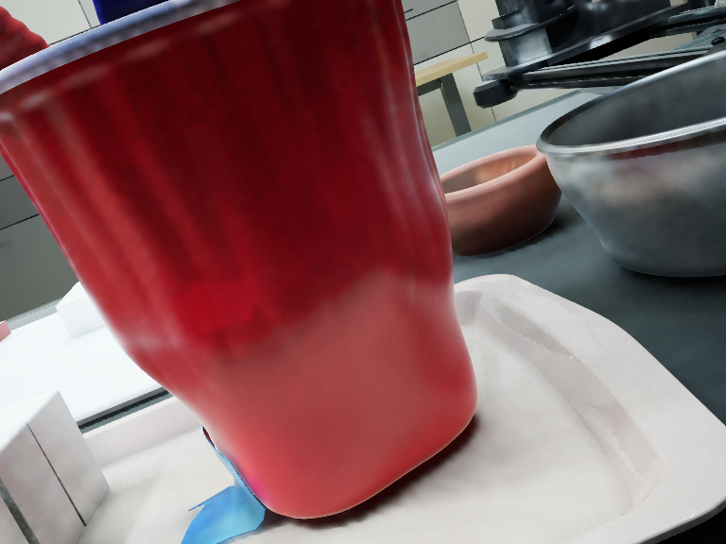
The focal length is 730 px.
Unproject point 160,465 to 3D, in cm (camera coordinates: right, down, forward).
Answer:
(-6.4, 6.1, 22.9)

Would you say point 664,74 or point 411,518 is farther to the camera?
point 664,74

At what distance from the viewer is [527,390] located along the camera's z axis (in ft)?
0.617

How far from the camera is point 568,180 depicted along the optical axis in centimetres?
22.8

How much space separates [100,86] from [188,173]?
0.020 meters

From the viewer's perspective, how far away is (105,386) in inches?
12.67

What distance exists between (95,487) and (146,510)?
0.026 m

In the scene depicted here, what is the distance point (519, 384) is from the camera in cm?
19.3

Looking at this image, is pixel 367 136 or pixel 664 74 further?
pixel 664 74

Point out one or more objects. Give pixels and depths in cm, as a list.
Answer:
- red plastic cup (292,139): 13.1 cm

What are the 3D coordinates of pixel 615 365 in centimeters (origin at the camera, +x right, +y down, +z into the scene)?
(5.7, 2.1, 16.4)

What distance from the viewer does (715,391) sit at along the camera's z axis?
163 millimetres

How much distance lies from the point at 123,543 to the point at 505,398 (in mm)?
105

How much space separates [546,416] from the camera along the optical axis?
0.569ft

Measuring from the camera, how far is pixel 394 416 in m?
0.158

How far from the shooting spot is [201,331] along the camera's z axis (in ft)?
0.465

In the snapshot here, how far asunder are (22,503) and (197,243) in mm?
95

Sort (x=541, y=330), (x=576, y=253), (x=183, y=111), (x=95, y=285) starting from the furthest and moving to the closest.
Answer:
(x=576, y=253) → (x=541, y=330) → (x=95, y=285) → (x=183, y=111)
